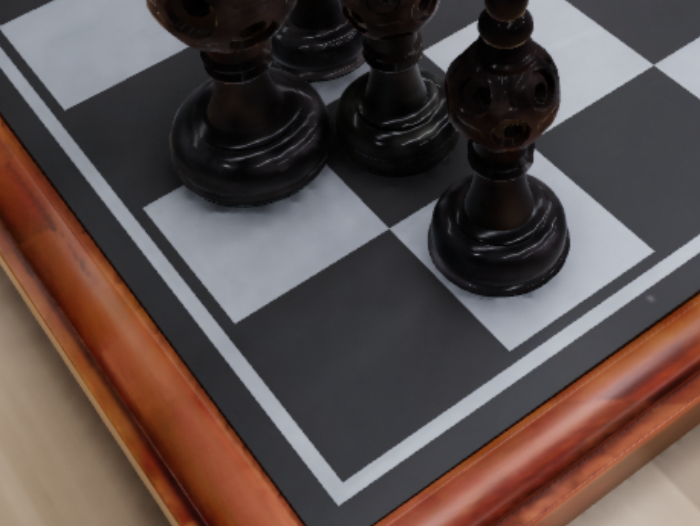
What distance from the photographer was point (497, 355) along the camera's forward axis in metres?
0.23

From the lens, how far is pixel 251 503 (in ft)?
0.71

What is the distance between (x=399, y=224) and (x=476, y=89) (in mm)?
52

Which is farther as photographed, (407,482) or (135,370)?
(135,370)

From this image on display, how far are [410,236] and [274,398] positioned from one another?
4.7 centimetres

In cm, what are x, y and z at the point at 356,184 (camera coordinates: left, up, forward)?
(-0.2, 1.8, 25.9)

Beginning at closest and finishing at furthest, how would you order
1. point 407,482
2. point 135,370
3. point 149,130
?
point 407,482
point 135,370
point 149,130

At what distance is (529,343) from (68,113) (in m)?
0.13

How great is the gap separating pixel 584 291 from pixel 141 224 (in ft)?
0.32

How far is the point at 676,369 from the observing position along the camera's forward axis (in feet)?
0.75

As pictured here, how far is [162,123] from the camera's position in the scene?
27.6 centimetres

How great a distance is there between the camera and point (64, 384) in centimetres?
25.7

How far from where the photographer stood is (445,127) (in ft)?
0.84

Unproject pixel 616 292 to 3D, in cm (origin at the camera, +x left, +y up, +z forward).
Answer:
(-5.4, -0.6, 23.6)

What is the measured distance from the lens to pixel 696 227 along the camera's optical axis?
24.5cm

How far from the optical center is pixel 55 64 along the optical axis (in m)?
0.29

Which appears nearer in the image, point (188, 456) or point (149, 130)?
point (188, 456)

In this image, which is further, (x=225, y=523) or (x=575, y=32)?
(x=575, y=32)

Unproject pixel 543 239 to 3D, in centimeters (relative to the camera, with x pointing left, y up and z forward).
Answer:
(-3.9, 0.5, 23.3)

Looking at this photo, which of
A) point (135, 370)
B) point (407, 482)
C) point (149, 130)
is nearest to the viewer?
point (407, 482)

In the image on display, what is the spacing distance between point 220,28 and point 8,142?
0.08m

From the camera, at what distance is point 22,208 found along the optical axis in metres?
0.27

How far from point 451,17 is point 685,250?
0.09 meters
